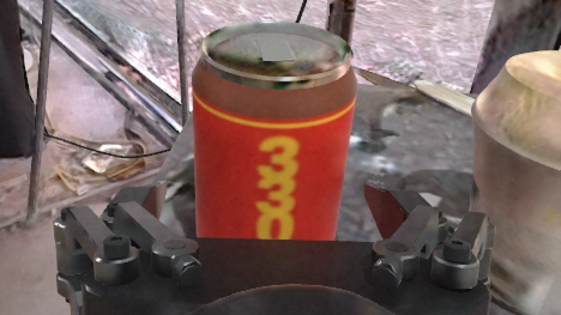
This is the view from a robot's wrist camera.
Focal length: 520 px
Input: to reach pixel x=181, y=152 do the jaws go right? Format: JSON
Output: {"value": false}
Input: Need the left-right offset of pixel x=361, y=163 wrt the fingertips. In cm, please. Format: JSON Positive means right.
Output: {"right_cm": 6.2}
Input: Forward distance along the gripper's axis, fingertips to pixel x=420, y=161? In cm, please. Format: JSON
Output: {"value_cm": 8.6}
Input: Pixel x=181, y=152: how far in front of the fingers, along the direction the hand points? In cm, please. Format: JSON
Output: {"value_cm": 8.9}
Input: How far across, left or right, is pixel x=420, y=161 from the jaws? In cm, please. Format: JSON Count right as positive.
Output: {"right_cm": 9.9}
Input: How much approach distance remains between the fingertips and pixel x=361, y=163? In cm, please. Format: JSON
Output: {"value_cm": 8.2}
